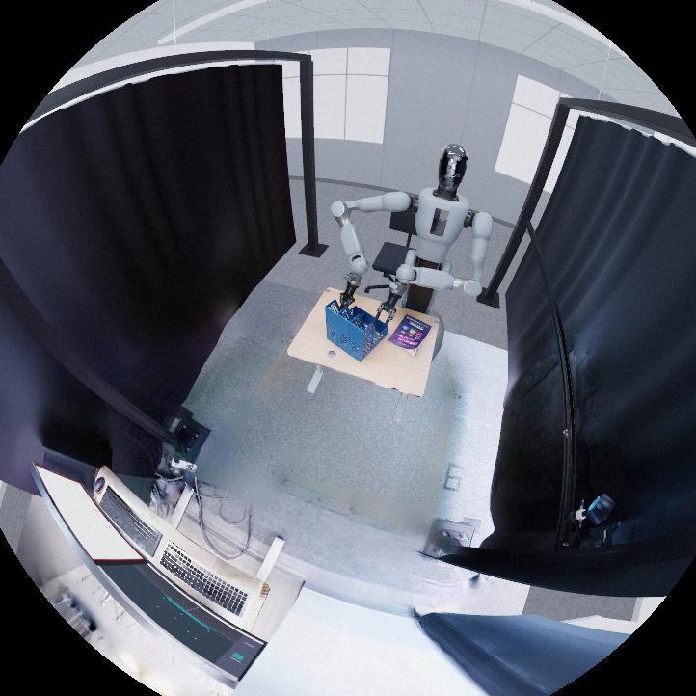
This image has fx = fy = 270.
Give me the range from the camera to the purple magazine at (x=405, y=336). 5.3 ft
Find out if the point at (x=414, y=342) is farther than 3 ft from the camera yep
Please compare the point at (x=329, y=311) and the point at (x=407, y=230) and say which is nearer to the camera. the point at (x=329, y=311)
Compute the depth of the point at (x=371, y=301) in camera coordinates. 5.9 ft
